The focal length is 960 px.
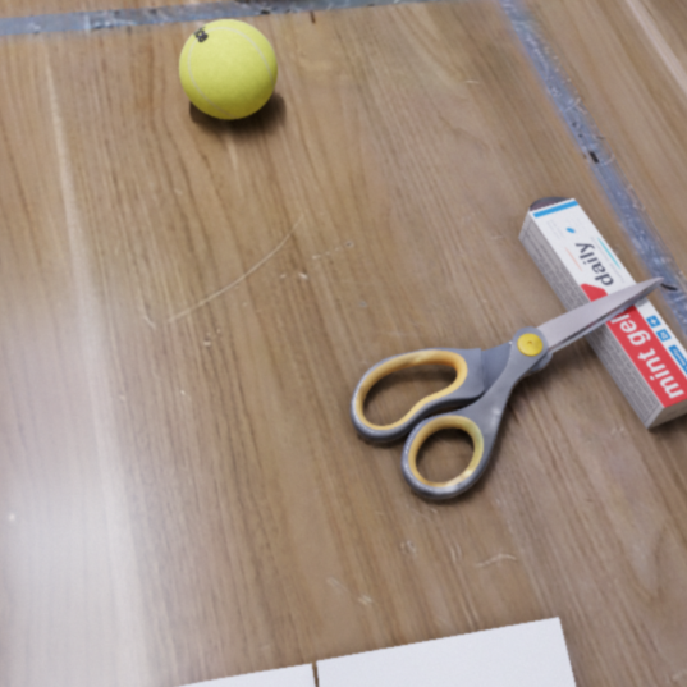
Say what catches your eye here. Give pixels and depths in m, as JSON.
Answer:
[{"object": "yellow-green ball", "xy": [225, 82], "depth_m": 0.595}, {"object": "scissors", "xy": [480, 385], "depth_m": 0.530}]

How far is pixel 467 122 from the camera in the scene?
26.20 inches

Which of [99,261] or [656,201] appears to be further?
[656,201]

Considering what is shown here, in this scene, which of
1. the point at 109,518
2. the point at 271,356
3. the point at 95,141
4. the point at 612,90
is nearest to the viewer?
the point at 109,518

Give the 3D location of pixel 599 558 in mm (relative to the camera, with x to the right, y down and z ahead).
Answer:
(133, 110, 507)

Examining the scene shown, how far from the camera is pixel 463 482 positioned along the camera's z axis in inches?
19.91

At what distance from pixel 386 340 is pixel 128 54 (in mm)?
287

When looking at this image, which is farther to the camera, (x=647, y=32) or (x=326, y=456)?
(x=647, y=32)

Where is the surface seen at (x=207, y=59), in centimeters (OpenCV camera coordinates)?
(-8.5, -17.8, 59.2)

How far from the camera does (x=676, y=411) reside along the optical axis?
54.3 centimetres

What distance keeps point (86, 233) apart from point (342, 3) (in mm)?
284

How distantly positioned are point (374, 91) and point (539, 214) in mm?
162

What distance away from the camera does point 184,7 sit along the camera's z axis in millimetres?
698

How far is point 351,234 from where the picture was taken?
60.2cm

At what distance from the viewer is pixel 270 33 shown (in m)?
0.69

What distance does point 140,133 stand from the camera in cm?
62.8

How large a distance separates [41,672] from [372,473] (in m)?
0.18

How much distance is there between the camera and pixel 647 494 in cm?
52.9
